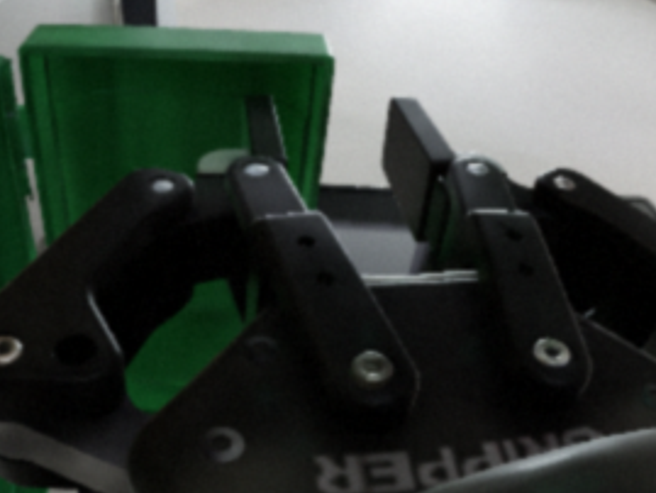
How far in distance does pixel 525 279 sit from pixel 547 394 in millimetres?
21

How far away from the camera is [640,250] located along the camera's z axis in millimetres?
115

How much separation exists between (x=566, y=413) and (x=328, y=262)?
41mm

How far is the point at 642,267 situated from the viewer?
4.53 inches

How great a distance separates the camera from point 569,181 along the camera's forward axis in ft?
0.427

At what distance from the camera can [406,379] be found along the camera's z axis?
7.8cm

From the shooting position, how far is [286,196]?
0.116 m

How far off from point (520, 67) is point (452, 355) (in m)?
1.647

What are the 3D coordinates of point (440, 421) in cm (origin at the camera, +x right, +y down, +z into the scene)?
(1.5, 2.3, 8.2)

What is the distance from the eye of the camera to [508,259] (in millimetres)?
100

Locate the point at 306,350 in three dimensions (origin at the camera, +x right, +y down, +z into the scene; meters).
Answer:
(-0.003, 0.014, 0.085)

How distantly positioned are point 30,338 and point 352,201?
57.7 centimetres

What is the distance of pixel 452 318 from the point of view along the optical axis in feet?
0.322

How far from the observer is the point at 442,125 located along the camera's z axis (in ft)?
4.189

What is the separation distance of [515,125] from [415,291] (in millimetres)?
1292

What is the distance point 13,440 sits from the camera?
8.0 cm

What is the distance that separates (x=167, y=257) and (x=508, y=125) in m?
1.280

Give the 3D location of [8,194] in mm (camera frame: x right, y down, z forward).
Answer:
(-82, -12, 153)
